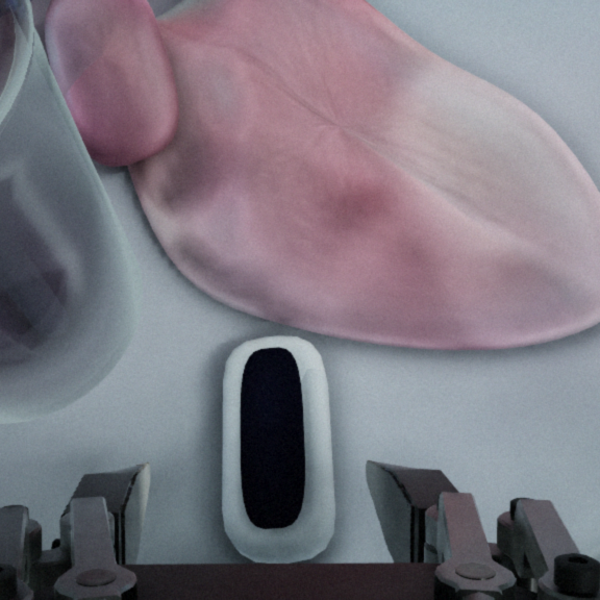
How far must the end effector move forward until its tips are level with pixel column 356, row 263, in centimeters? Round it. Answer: Something like 4 cm.
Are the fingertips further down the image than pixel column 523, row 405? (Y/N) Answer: Y.
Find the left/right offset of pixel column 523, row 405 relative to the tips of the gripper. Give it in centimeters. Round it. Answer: Looks like 8 cm to the right.
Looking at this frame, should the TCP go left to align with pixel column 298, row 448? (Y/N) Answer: N
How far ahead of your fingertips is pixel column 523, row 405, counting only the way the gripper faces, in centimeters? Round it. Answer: Close to 2 cm.
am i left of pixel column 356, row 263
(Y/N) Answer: Y
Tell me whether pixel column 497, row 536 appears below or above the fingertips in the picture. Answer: Pixel column 497, row 536 appears below the fingertips in the picture.
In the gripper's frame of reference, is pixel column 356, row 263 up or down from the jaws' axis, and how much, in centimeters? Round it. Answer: Shift 5 cm up to line up.
